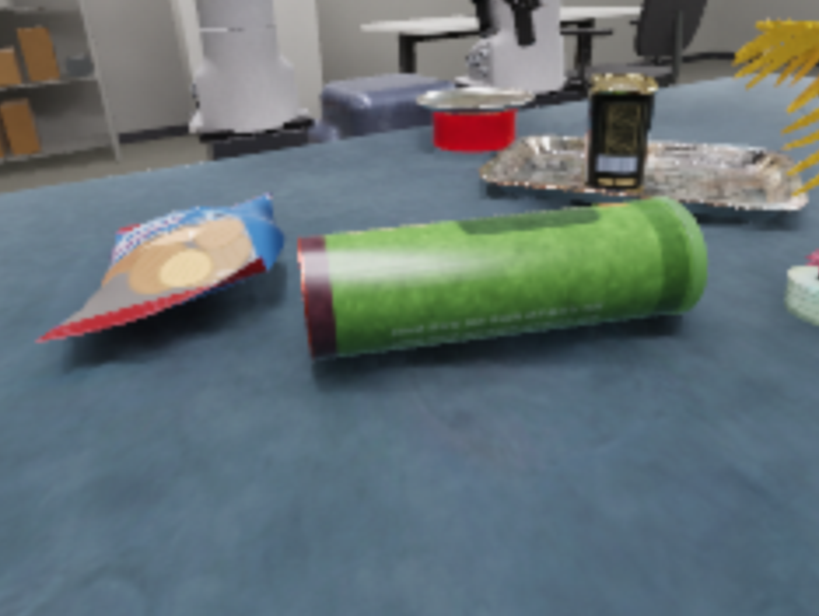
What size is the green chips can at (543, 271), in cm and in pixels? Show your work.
Physical size ≈ 19.6 cm
Edges: (305, 298), (692, 255)
Apparent size = √((692 - 305)² + (298 - 255)²) = 389 px
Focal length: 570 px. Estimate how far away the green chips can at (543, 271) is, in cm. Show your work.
Distance = focal length × physical size / apparent size = 570 × 19.6 / 389 = 28.7 cm
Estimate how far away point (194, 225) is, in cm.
38.6
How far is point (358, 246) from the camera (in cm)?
28.5
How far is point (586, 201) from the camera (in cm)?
49.9
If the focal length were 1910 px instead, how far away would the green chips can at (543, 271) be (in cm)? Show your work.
Distance = focal length × physical size / apparent size = 1910 × 19.6 / 389 = 96.2 cm
